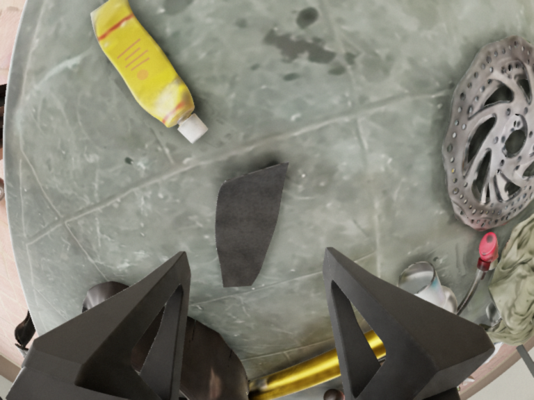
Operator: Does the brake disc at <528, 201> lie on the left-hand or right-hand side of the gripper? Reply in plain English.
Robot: Relative to my fingers, the brake disc at <528, 201> is on my right.
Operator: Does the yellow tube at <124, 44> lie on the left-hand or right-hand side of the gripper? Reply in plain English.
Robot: Relative to my fingers, the yellow tube at <124, 44> is on my left.
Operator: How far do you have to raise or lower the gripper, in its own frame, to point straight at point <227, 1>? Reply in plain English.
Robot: For the arm to point straight at point <227, 1>, its up/down shift in the end effector's frame is 4.5 inches up.
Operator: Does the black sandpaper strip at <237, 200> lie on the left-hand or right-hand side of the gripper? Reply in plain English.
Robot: Relative to my fingers, the black sandpaper strip at <237, 200> is on my left.
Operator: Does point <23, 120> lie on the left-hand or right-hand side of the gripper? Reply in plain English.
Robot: Relative to my fingers, point <23, 120> is on my left.
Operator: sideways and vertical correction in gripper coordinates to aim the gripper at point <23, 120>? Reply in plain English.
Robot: The in-plane displacement from the gripper axis to point <23, 120> amounts to 6.4 inches to the left and 2.6 inches up.
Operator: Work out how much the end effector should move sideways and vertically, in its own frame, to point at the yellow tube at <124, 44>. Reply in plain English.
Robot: The sideways and vertical offset from the gripper's axis to the yellow tube at <124, 44> is 2.7 inches to the left and 3.8 inches up.
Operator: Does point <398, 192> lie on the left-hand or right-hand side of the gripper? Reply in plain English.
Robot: Relative to my fingers, point <398, 192> is on my right.
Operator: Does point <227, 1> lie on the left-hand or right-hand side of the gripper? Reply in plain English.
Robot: Relative to my fingers, point <227, 1> is on my left.
